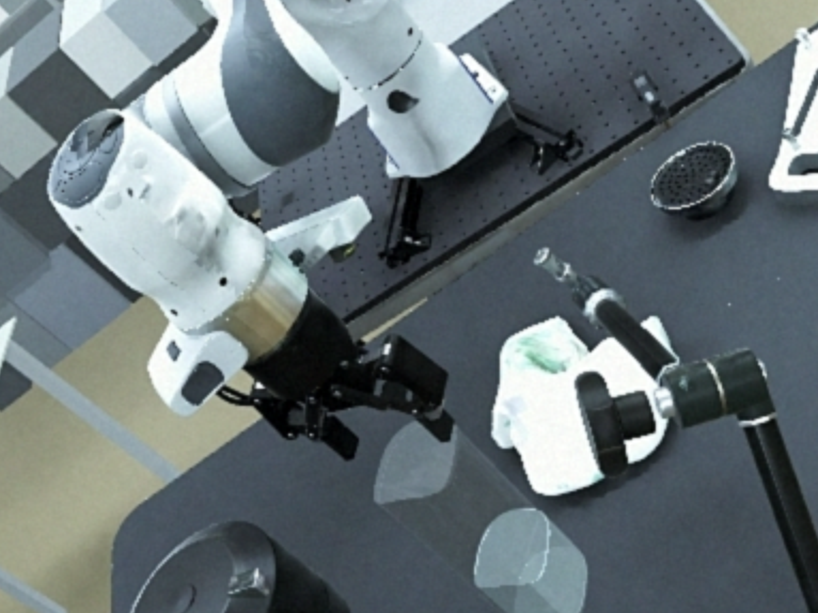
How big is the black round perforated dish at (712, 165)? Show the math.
Real size ~ 9.1 cm
Edge pixels: (666, 213), (730, 149)
Apparent size = sqrt((730 - 666)**2 + (213 - 149)**2) = 91 px
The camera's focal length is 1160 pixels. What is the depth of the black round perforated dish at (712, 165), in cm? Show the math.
Distance = focal length * real size / apparent size = 1160 * 9.1 / 91 = 116.0 cm
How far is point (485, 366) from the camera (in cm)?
127.3
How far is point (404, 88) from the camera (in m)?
1.422
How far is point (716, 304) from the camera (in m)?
1.114
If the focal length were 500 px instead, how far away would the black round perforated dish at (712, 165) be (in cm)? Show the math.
Distance = focal length * real size / apparent size = 500 * 9.1 / 91 = 50.0 cm
